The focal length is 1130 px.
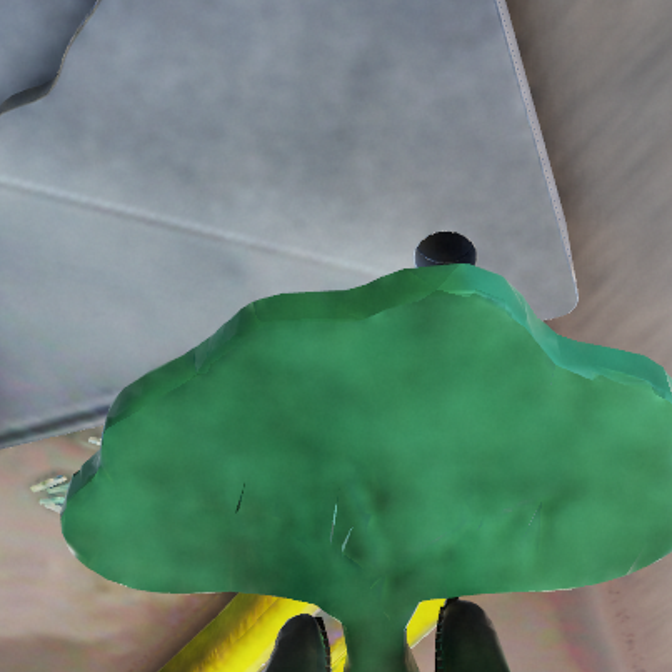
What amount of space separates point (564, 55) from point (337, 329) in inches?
3.14

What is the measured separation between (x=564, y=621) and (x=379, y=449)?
147 mm

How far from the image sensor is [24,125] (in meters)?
0.14

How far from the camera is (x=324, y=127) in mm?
135

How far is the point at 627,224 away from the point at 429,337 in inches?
3.52

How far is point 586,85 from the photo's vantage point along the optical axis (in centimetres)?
14.9

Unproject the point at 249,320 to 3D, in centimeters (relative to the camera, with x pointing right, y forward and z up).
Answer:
(-0.6, 8.3, 0.1)

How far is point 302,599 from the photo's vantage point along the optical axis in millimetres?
102

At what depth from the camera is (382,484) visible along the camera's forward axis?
0.09 meters

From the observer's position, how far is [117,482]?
0.09m

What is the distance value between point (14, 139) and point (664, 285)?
0.309 ft

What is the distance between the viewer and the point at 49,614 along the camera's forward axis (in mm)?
229

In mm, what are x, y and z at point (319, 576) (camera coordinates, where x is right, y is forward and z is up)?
(-1, 100, -21)

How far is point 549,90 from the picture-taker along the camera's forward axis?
0.491 ft

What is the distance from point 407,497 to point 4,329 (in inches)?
3.32

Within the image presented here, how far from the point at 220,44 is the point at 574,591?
13.3 centimetres

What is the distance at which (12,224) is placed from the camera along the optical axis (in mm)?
147

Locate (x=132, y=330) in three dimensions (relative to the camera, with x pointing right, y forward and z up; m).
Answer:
(-0.028, 0.157, 0.001)
